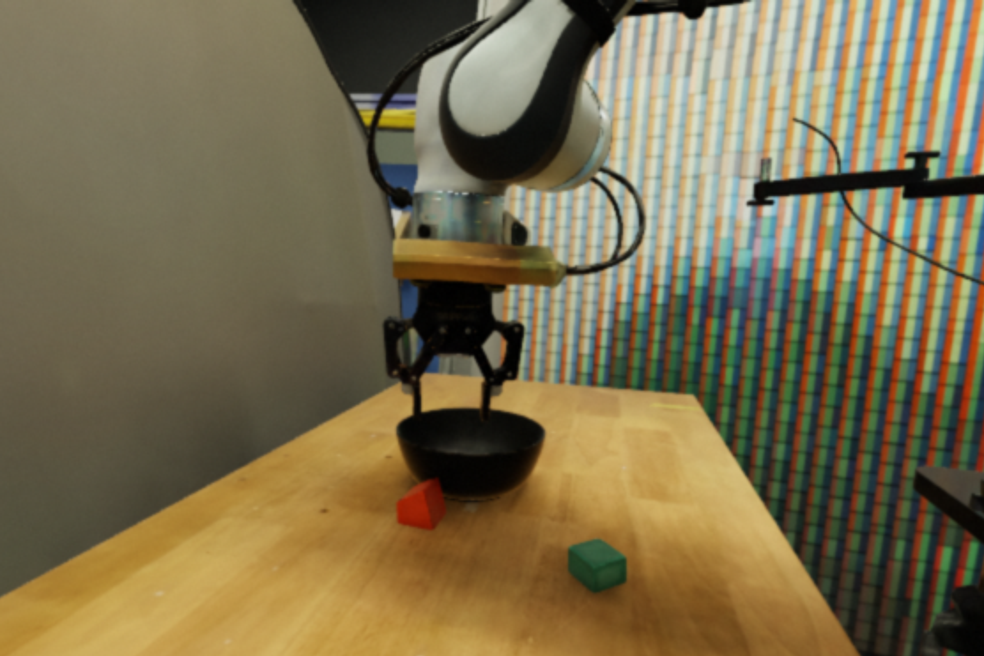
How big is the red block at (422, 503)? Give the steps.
Physical size ~ 4.9 cm
Opposite edges: (396, 503), (443, 503)
Apparent size = 443 - 396 = 47 px
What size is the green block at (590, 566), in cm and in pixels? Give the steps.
Physical size ~ 4.6 cm
Opposite edges: (568, 566), (626, 566)
Apparent size = 626 - 568 = 58 px
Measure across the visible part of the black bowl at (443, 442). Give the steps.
Physical size ~ 15.0 cm
Opposite edges: (401, 454), (541, 454)
Apparent size = 541 - 401 = 140 px
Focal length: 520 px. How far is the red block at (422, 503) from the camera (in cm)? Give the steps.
Depth = focal length * physical size / apparent size = 520 * 4.9 / 47 = 54.2 cm
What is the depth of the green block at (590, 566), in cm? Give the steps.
Depth = focal length * physical size / apparent size = 520 * 4.6 / 58 = 41.2 cm
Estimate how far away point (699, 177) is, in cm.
115.6
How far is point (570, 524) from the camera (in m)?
0.514
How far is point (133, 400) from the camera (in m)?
0.533
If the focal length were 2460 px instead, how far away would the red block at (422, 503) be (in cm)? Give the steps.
Depth = focal length * physical size / apparent size = 2460 * 4.9 / 47 = 256.5 cm
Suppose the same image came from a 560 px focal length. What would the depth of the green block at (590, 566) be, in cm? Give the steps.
Depth = focal length * physical size / apparent size = 560 * 4.6 / 58 = 44.4 cm
